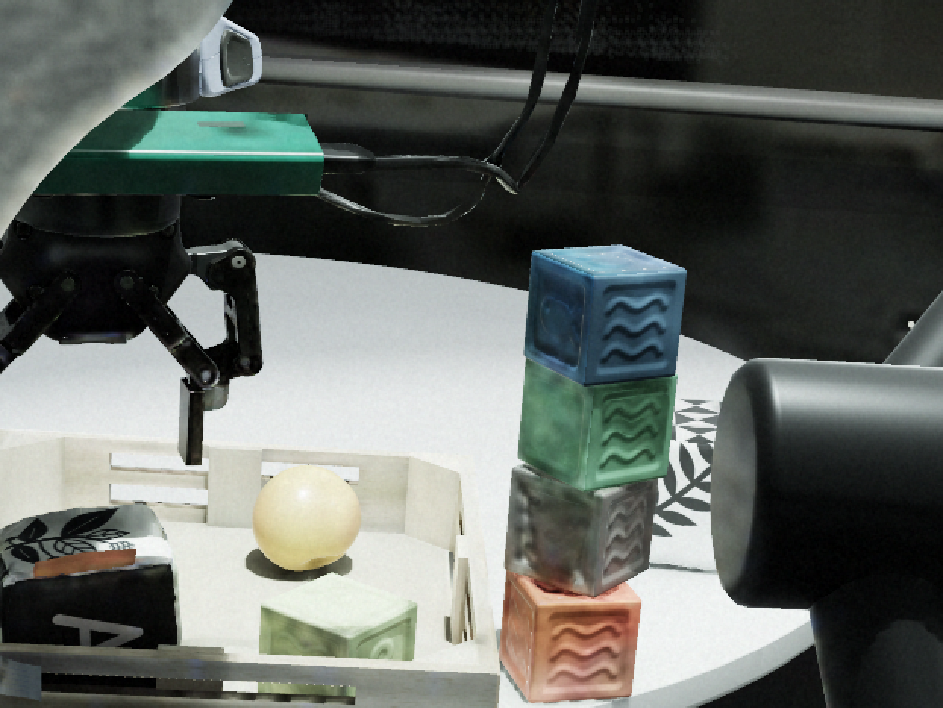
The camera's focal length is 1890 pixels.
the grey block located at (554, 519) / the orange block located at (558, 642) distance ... 5.9 centimetres.
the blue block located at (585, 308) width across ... 7.2 centimetres.
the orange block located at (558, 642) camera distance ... 90.6 centimetres.
